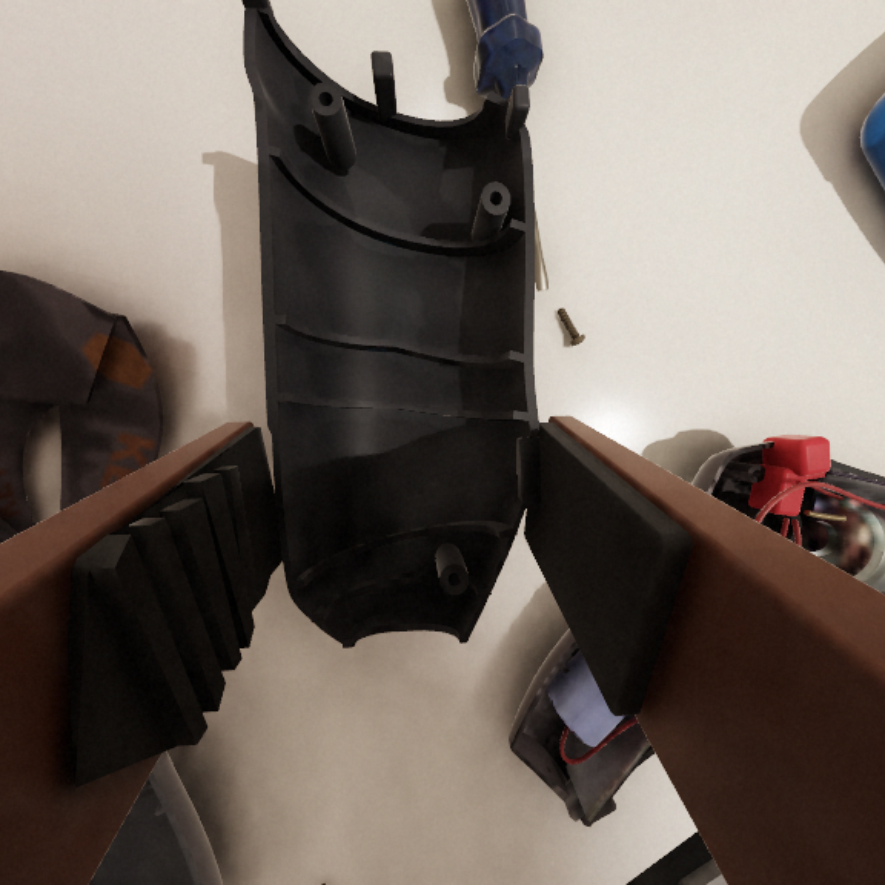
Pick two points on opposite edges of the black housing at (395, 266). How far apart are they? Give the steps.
True size ~ 10.8 cm
Opposite edges: (385, 51), (413, 631)
Size in pixels = sqrt((413 - 385)**2 + (631 - 51)**2) = 581 px
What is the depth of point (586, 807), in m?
0.10
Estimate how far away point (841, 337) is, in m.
0.12
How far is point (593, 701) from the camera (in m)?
0.10
